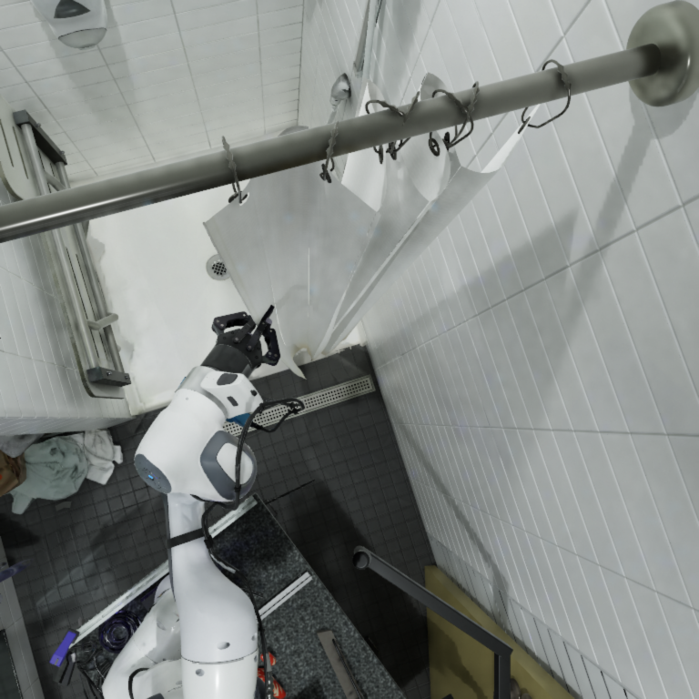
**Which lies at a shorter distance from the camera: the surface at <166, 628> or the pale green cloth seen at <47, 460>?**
the surface at <166, 628>

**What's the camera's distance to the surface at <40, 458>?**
2.15 metres

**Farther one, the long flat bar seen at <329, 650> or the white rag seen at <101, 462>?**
the white rag

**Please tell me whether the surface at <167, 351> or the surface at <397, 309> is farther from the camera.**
the surface at <167, 351>

